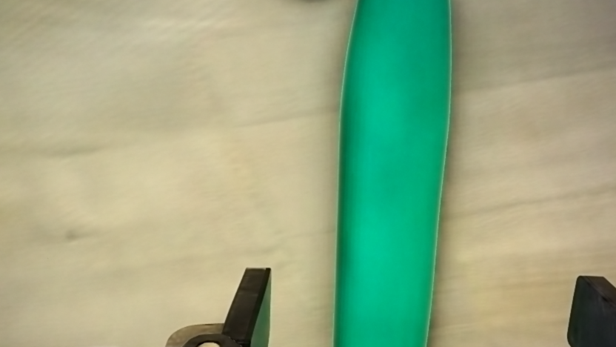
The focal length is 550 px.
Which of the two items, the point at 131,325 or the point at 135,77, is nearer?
the point at 135,77

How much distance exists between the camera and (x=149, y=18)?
243mm

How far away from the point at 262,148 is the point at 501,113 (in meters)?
0.111

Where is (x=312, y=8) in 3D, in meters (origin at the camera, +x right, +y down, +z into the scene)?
(0.002, -0.071, 0.238)

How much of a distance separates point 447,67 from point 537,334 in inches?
6.11

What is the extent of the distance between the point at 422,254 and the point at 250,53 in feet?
0.384

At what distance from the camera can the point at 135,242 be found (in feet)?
0.911

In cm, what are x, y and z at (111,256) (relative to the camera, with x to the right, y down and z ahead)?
(-9.8, 4.1, 28.1)

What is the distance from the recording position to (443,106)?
222 mm

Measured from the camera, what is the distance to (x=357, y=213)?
236 mm

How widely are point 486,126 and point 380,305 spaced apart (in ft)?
0.311

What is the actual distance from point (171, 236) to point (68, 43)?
0.329ft

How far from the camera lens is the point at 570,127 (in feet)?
0.811

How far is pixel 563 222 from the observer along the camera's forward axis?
262 millimetres

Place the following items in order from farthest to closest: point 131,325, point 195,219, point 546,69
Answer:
point 131,325, point 195,219, point 546,69

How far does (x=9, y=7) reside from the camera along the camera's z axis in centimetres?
24.5

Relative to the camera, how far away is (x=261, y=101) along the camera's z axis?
25.2 centimetres

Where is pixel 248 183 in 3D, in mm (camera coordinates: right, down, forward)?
(-28, 5, 265)

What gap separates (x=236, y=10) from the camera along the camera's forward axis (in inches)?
9.45

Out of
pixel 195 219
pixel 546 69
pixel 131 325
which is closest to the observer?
pixel 546 69

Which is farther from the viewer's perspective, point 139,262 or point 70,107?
point 139,262

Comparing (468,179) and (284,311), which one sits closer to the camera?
(468,179)

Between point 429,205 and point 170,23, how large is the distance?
0.137 metres
